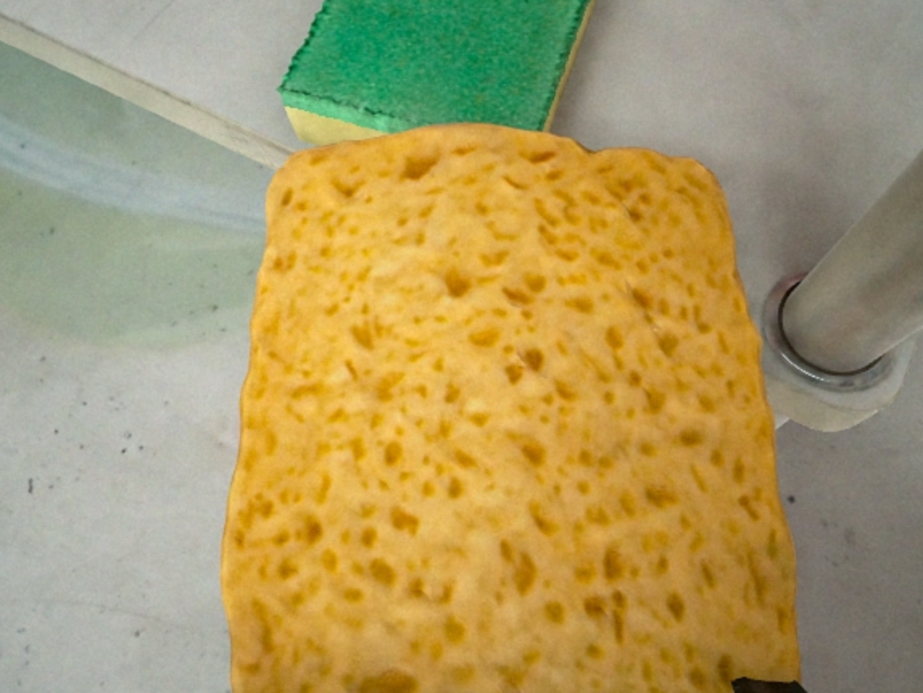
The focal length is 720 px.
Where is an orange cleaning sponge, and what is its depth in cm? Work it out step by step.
Position in the image: (484, 618)
Edges: (235, 466), (776, 466)
Size in pixels = 776 - 235 = 541 px
Real size ≈ 6.5 cm
Distance = focal length * real size / size in pixels = 720 * 6.5 / 541 = 8.7 cm
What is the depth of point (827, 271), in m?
0.153
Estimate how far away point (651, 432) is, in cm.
8.7
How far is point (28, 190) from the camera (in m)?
0.277
